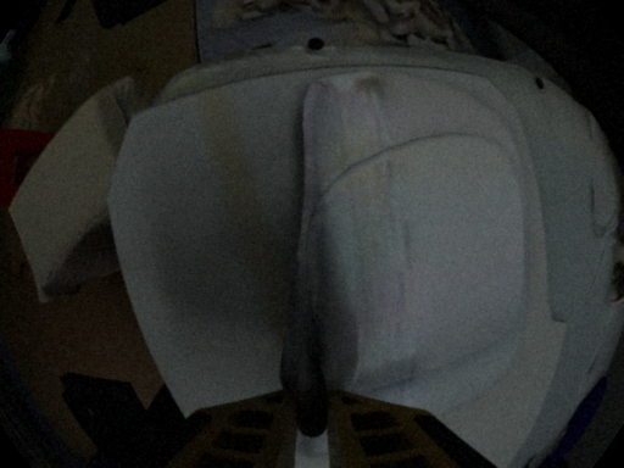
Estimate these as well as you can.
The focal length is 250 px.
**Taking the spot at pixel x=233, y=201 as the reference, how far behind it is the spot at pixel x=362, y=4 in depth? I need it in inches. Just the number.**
21.1

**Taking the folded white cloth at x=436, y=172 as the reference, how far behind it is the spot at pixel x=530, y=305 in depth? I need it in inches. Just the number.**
1.1

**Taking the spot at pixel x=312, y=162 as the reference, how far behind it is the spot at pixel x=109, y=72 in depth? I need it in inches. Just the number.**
22.5

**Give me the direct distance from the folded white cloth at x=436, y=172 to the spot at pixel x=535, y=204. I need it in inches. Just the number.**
3.8

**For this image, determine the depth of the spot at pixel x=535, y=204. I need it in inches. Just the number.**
4.7

